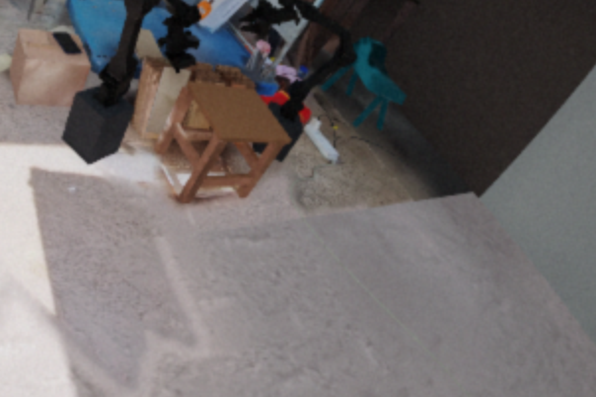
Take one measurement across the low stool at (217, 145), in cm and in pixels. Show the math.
Actual span ≈ 38.3 cm
Opposite edges: (172, 109), (259, 179)
Apparent span = √((259 − 172)² + (179 − 109)²) = 112 px
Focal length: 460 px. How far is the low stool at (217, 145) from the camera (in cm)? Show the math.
Depth = focal length × actual span ÷ apparent span = 460 × 38.3 ÷ 112 = 157.3 cm
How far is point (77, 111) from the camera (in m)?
1.322
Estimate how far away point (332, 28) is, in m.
1.658
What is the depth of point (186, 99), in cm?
145.7
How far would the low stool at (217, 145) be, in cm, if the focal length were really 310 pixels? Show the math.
Depth = focal length × actual span ÷ apparent span = 310 × 38.3 ÷ 112 = 106.0 cm
